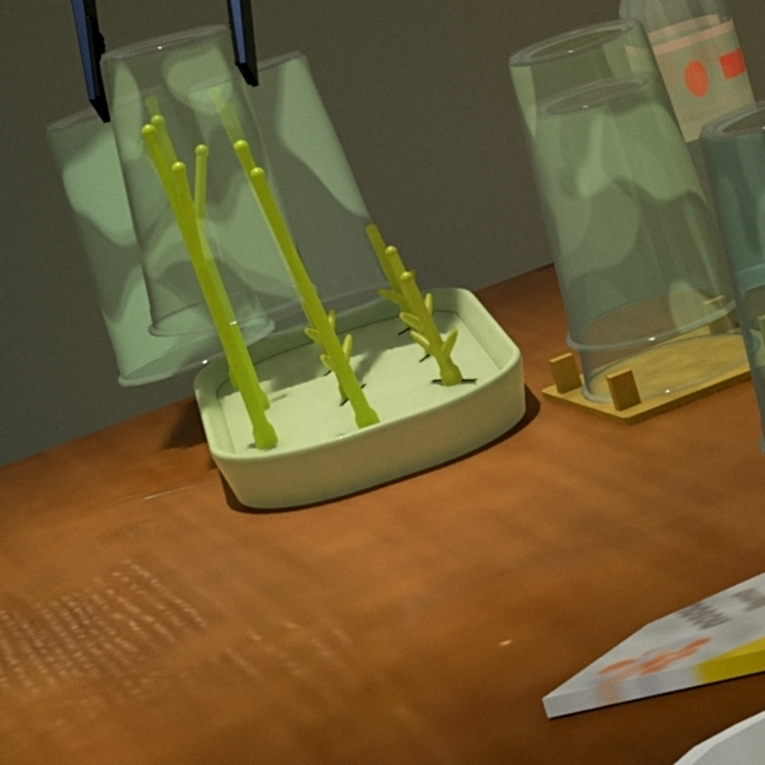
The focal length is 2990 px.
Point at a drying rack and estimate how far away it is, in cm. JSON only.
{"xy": [443, 398], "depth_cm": 153.5}
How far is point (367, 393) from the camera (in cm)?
159.2
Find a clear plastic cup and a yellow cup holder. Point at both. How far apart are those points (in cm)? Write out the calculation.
Clear plastic cup: at (598, 86), depth: about 146.7 cm
Yellow cup holder: at (628, 397), depth: about 148.6 cm
Difference across the image: about 15.4 cm
Depth difference = 148.6 - 146.7 = 1.9 cm
Total distance = sqrt(difference across the image^2 + depth difference^2) = sqrt(15.4^2 + 1.9^2) = 15.5 cm
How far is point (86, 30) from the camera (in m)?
1.589
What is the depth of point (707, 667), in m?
1.099
